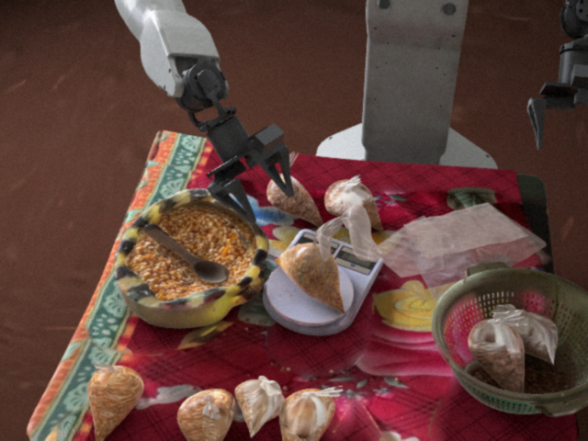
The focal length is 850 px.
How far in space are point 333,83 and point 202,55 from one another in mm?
1907

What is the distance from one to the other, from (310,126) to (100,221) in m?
0.825

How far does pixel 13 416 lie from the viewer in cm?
209.3

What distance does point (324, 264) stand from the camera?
4.355 feet

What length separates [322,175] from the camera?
1.678 meters

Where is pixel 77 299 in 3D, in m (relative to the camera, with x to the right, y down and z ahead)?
(-0.607, 0.220, 2.384)

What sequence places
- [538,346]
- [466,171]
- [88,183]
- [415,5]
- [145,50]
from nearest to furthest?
[538,346] < [145,50] < [415,5] < [466,171] < [88,183]

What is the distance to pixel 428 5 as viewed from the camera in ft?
5.084

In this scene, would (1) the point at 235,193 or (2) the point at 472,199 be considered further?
(2) the point at 472,199

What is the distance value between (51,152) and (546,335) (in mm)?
2067

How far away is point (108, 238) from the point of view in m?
2.568

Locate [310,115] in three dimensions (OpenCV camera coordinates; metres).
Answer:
(0.058, -0.376, 3.044)

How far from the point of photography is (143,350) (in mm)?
1328

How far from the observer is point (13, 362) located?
2.218 m

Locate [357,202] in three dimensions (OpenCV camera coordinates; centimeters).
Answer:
(11.5, -3.2, 153.0)

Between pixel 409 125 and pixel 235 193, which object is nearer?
pixel 235 193

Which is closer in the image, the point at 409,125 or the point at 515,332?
the point at 515,332

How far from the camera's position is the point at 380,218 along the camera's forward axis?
62.11 inches

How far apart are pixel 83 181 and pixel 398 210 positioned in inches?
58.13

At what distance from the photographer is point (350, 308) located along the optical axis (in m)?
1.393

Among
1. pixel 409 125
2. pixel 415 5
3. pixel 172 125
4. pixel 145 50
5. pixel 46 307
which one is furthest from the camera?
pixel 172 125

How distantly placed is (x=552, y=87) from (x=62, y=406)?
34.56 inches

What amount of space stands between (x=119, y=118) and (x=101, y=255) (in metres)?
0.698
